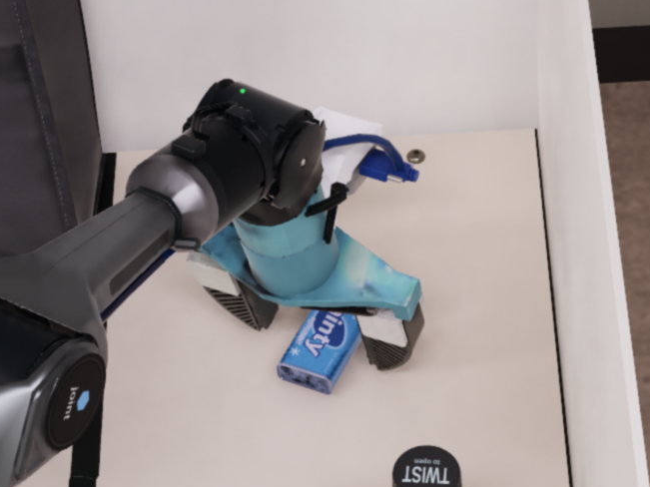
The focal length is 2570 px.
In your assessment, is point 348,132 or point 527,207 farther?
point 527,207

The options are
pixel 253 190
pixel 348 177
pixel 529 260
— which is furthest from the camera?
pixel 529 260

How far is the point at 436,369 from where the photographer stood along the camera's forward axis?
1.706m

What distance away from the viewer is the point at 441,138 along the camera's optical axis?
1848 millimetres

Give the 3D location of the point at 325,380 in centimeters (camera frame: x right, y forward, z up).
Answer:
(0.1, 168.7, -9.0)

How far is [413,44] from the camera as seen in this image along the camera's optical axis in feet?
5.853

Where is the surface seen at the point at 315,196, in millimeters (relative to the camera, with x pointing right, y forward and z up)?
(-6, 1529, 28)

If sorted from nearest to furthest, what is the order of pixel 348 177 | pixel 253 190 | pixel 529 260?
pixel 253 190, pixel 348 177, pixel 529 260

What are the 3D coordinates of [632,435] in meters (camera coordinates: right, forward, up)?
(0.140, 1.171, -0.087)

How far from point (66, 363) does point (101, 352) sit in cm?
4.6

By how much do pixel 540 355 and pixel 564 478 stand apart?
102 millimetres

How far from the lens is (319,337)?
5.605ft

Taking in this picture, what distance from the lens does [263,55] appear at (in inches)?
70.43

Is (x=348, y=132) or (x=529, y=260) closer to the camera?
(x=348, y=132)

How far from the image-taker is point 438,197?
1.810m

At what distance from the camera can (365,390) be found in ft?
5.571

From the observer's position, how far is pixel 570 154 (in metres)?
1.495

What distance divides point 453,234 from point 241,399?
0.202 metres

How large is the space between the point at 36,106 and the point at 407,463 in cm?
36.5

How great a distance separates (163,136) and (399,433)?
0.313m

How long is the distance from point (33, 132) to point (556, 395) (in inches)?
15.05

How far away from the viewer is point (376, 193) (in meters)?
1.816
